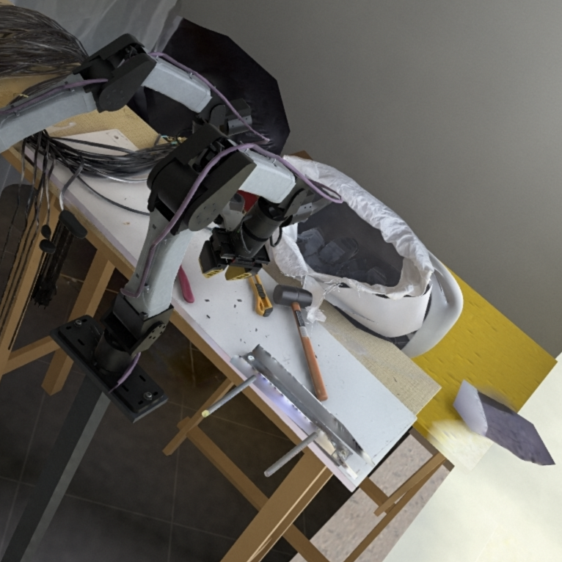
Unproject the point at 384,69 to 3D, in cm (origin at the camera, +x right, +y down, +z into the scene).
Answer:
(39.9, -81.9, 295.1)

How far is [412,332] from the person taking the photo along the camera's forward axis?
176.0 centimetres

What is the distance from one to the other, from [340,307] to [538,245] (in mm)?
1454

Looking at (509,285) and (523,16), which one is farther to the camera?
(509,285)

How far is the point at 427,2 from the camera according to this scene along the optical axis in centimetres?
278.0

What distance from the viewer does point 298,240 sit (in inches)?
72.40

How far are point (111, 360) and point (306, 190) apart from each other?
415 millimetres

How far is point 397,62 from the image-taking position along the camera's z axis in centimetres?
291.3

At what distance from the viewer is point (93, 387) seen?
1.282 m

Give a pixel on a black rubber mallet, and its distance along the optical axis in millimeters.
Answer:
(301, 295), 1578 millimeters

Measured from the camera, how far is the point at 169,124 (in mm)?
2677

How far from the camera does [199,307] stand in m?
1.474

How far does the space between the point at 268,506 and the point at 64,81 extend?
2.974 ft

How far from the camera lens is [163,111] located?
2.732 metres

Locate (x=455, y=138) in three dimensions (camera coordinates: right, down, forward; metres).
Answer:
(0.658, -0.537, 2.875)

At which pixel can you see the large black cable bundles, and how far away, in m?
(15, 51), 1.777 m

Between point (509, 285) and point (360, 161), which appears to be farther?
point (360, 161)

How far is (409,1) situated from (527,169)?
2.489ft

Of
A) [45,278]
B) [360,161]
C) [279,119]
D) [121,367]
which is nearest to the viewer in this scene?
[121,367]
